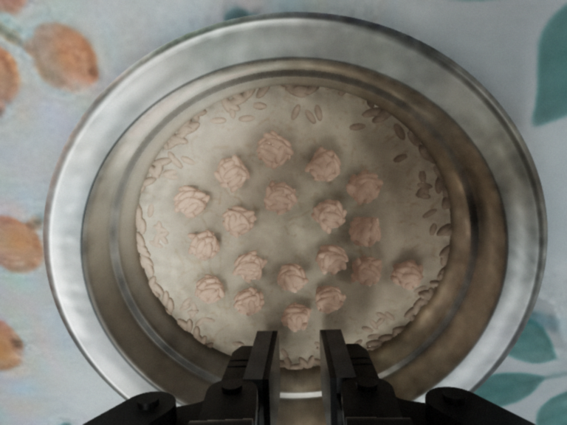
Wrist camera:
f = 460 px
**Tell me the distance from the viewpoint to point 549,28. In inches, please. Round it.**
roughly 5 in

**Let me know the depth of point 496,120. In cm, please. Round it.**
roughly 11 cm

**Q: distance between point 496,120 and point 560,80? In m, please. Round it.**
roughly 0.05 m

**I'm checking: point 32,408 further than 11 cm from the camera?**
yes

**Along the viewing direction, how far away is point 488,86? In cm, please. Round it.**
roughly 14 cm

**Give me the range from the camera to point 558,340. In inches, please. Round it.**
roughly 7 in

